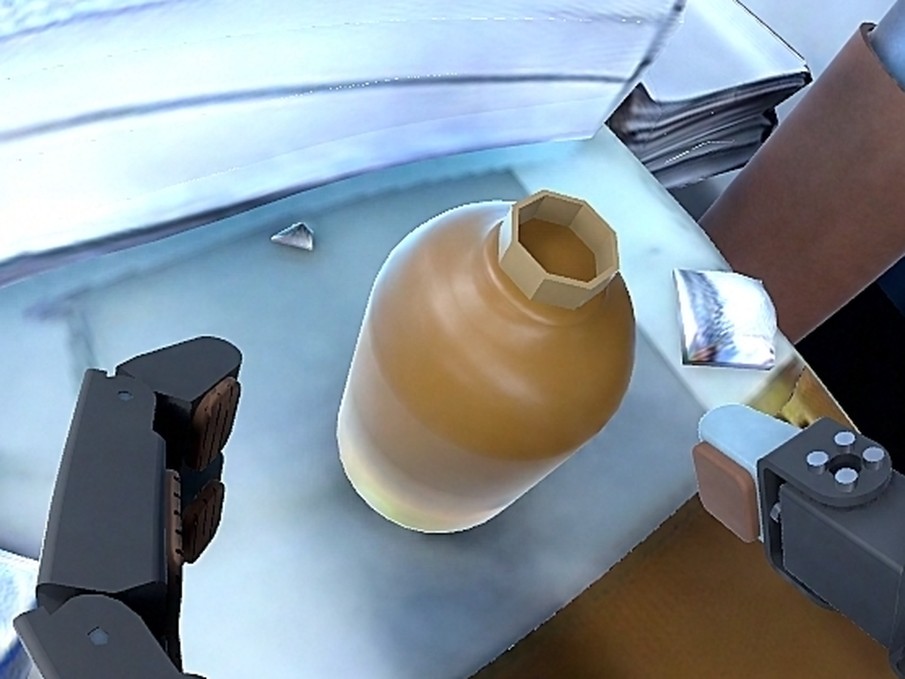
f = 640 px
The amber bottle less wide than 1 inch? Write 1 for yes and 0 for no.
0
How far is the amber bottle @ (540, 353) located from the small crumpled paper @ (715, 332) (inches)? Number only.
7.2
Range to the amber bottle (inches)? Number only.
5.1
